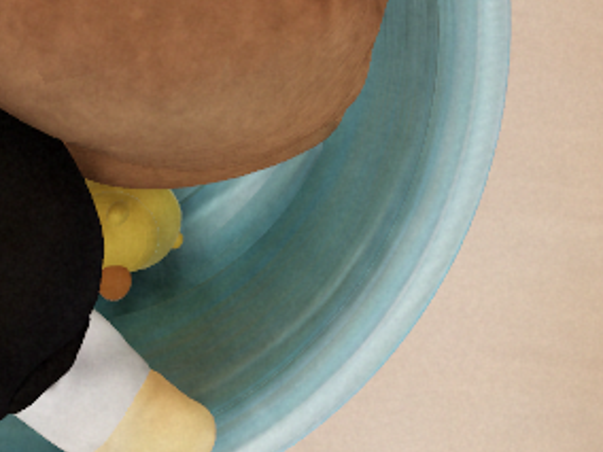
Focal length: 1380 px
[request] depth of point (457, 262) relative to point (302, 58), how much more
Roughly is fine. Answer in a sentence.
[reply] Measured from the camera, point (457, 262) sits behind point (302, 58) by 18cm.
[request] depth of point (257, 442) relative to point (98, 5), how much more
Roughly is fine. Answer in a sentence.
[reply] Measured from the camera, point (257, 442) sits behind point (98, 5) by 12cm.
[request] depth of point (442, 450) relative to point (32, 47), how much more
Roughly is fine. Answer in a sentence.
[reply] Measured from the camera, point (442, 450) sits behind point (32, 47) by 21cm.
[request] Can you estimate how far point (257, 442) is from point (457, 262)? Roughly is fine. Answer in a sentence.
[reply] Between point (457, 262) and point (257, 442), the distance is 11cm.
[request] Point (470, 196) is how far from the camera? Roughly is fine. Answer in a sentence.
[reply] The range from the camera to point (470, 196) is 33cm.
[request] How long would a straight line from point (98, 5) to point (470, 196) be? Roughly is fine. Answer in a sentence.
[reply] A string stretched from point (98, 5) to point (470, 196) would measure 13cm.
